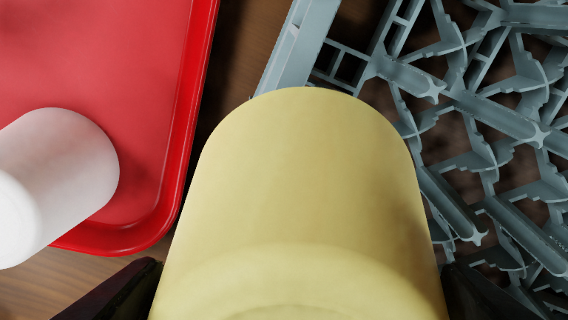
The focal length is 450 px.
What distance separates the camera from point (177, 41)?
26.9 centimetres

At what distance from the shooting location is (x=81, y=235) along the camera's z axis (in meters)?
0.302

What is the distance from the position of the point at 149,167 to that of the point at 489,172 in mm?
216

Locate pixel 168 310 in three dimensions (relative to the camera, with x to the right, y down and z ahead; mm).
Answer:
(-19, 24, 72)

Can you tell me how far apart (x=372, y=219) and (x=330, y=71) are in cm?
19.3

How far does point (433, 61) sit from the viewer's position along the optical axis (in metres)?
0.278

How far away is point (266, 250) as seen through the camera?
0.228 feet

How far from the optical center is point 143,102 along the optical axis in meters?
0.281

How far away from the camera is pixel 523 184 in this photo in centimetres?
30.5

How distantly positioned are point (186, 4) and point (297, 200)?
215mm

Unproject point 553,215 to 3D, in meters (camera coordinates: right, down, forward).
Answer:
(0.180, 0.037, 0.298)

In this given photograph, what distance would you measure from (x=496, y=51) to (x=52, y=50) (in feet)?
0.863

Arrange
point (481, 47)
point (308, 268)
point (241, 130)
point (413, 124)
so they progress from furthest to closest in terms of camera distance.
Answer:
point (481, 47) → point (413, 124) → point (241, 130) → point (308, 268)

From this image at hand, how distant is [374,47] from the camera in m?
0.256

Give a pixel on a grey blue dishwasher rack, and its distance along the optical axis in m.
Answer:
[450, 215], 0.231 m

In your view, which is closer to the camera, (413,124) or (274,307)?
(274,307)

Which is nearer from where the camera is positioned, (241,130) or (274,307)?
(274,307)

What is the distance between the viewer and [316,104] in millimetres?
127
